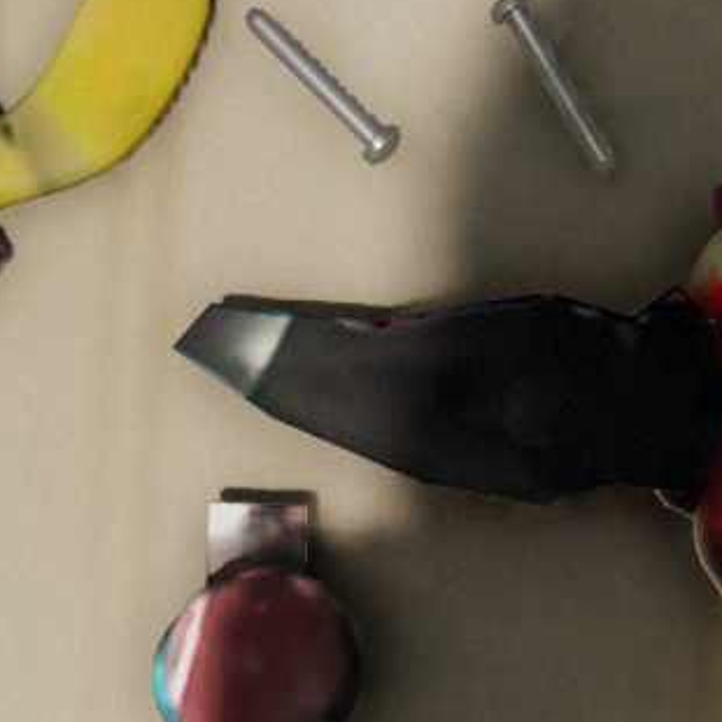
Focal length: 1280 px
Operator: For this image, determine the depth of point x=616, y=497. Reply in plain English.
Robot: 207 millimeters from the camera.
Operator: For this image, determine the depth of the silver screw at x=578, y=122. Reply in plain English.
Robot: The depth is 208 millimeters.
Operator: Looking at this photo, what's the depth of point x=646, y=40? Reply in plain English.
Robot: 213 millimeters, roughly.
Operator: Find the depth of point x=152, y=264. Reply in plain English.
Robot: Approximately 210 millimeters.
